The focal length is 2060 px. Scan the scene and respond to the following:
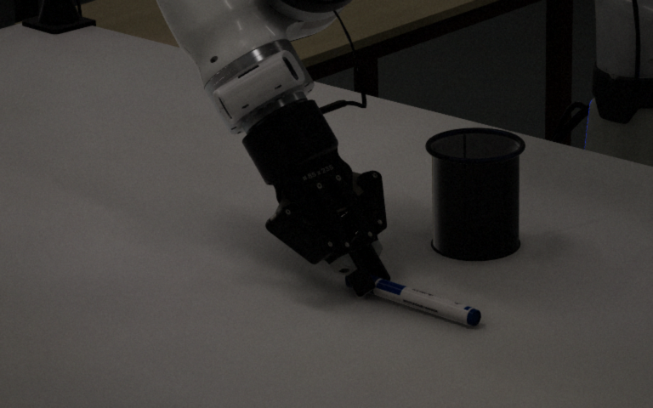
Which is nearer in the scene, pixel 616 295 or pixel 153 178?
pixel 616 295

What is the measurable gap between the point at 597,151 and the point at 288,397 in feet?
2.782

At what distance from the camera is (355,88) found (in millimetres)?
3473

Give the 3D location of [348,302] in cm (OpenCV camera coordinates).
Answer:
(1.9, 8.6, 180.4)

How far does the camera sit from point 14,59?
253.7 cm

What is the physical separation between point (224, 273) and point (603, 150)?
65.3 centimetres

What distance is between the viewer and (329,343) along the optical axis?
172.3 centimetres

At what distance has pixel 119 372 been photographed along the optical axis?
1.682 meters

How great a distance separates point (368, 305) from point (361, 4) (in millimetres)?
1221

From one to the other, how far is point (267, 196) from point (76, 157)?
246mm

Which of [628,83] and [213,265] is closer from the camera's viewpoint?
[213,265]

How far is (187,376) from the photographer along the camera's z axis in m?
1.672

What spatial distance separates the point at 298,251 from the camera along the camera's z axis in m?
1.796

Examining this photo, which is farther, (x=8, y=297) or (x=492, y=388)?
(x=8, y=297)

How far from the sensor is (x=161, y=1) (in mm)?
1835

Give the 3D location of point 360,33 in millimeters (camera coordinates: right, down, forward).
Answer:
(47, -233, 2817)

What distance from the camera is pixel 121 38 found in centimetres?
260.9

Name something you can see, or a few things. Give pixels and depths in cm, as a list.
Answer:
- pen holder [486, 175]: 185.5 cm
